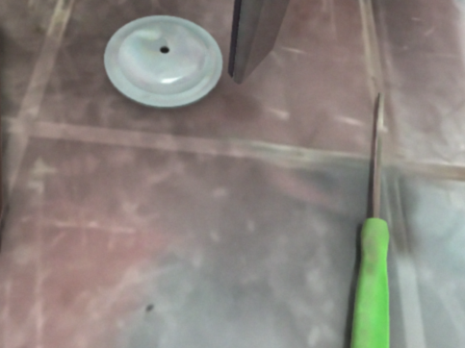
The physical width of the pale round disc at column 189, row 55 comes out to 0.050m.
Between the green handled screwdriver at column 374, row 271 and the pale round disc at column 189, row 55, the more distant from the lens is the pale round disc.
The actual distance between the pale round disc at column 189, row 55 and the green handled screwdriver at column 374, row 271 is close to 0.111m.
